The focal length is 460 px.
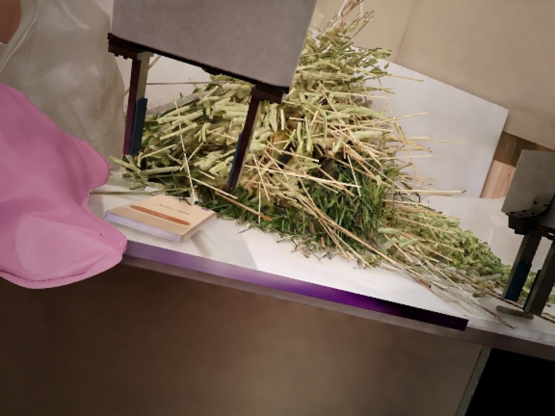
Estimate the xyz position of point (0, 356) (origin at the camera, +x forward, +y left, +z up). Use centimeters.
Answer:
(99.2, 60.4, -32.4)

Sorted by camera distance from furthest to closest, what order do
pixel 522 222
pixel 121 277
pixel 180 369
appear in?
pixel 180 369, pixel 121 277, pixel 522 222

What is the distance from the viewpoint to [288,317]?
1110mm

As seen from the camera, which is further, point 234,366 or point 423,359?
point 423,359

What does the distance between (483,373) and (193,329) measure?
0.78 meters

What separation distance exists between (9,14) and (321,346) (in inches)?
38.80

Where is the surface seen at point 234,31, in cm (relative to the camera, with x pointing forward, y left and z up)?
(35.9, 3.4, 13.9)

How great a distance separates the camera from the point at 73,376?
103.3 cm

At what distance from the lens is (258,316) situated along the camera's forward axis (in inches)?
43.06

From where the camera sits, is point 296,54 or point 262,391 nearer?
point 296,54

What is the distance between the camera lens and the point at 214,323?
107.5 cm

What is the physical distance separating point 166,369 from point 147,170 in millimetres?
606

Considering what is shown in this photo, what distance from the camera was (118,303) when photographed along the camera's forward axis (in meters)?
1.02

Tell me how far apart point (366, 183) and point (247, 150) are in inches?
14.61

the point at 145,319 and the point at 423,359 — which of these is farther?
the point at 423,359

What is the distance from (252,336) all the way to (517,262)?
679 millimetres

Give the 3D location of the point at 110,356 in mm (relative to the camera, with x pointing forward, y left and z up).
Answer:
(1041, 382, -340)

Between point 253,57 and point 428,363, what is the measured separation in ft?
3.58

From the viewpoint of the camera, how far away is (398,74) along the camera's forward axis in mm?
1034

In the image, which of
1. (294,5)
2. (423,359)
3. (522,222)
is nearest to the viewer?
(294,5)

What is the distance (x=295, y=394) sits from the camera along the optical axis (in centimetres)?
115.7

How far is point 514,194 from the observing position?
23.72 inches

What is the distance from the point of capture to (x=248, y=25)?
1.167 ft
